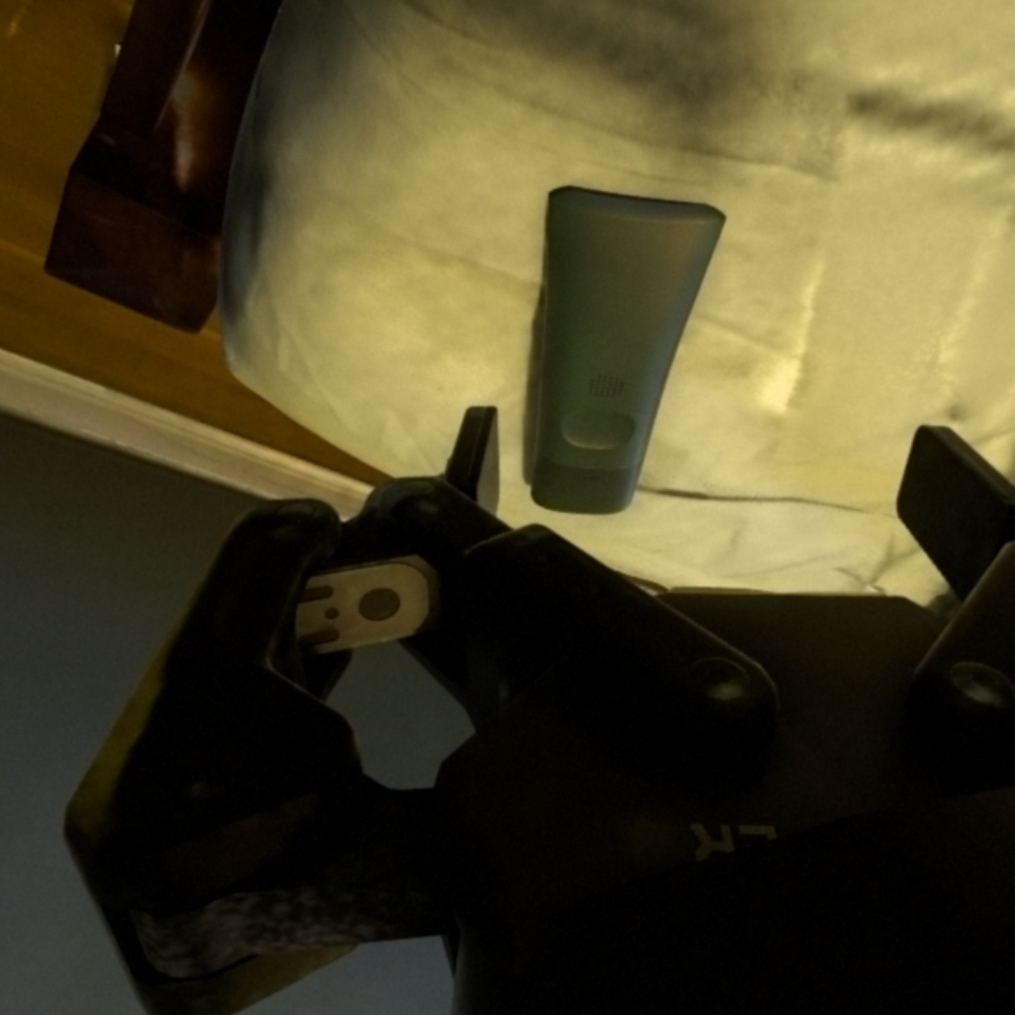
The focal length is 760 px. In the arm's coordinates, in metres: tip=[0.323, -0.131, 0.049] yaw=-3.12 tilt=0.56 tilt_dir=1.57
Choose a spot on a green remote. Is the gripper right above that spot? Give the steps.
Green remote: at (597, 261)
Where the gripper would land: (683, 196)
Offset right in the image ≈ -0.022 m
Offset up in the image ≈ -0.020 m
Image right, in the arm's axes = (cos(yaw), sin(yaw)) = (cos(-3.12), sin(-3.12)) = (-1.000, -0.022)
Image up, in the arm's axes = (-sin(yaw), cos(yaw)) = (0.022, -1.000)
Move = offset right · image right + offset up · image up = -0.022 · (-1.000, -0.022) + (-0.020) · (0.022, -1.000) = (0.022, 0.020) m
New position = tip + move = (0.323, -0.131) + (0.022, 0.020) = (0.345, -0.111) m
Distance to move = √(0.022² + 0.020²) = 0.030 m
Lined up (within 0.02 m)? 0.030 ≥ 0.02, so no
